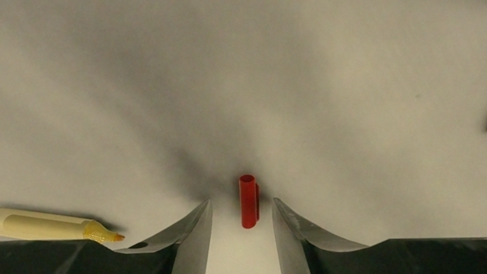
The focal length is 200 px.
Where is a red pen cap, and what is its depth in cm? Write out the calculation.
Location: (251, 204)
Opposite edges: (248, 174), (251, 228)
Span in the image = √((251 − 248)² + (228 − 174)²) = 54 px
True span ≈ 4.1 cm
Depth = focal length × true span ÷ span in the image = 200 × 4.1 ÷ 54 = 15.2 cm
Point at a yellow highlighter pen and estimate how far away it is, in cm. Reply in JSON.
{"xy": [28, 229], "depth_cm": 15.3}
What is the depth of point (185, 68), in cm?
11.2
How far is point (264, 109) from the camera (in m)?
0.121
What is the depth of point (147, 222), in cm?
16.6
